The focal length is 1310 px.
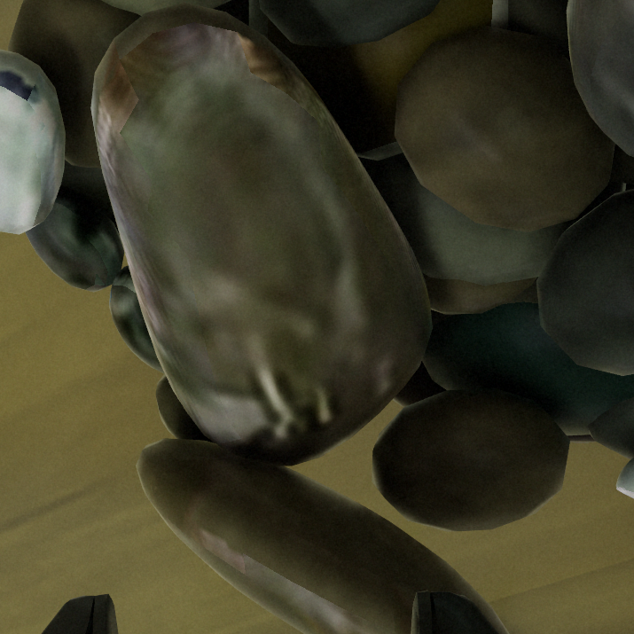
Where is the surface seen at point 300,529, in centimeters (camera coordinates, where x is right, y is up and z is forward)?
(-0.2, -2.8, 17.2)

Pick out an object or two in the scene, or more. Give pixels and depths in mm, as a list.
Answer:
- olive brown pebble (348, 544): 172 mm
- grey brown pebble (237, 172): 154 mm

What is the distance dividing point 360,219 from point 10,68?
1.95 inches

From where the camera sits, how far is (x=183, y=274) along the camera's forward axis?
0.532ft

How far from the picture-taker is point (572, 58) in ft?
0.466

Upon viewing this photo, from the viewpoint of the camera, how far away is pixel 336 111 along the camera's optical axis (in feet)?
0.583

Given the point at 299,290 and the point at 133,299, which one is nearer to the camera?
the point at 299,290

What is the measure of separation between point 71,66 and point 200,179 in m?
0.037

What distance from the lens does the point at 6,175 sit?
0.564ft

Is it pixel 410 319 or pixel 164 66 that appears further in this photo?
pixel 410 319

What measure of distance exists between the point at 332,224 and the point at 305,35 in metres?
0.026

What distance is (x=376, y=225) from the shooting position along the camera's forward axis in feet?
0.573

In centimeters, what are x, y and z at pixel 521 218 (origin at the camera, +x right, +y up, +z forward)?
(2.7, 1.3, 17.3)

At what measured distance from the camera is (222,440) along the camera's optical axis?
18.9cm

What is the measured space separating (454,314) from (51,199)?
67 millimetres

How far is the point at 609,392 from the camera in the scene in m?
0.206

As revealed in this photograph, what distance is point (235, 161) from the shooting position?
0.153 meters

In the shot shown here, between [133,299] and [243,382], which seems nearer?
[243,382]
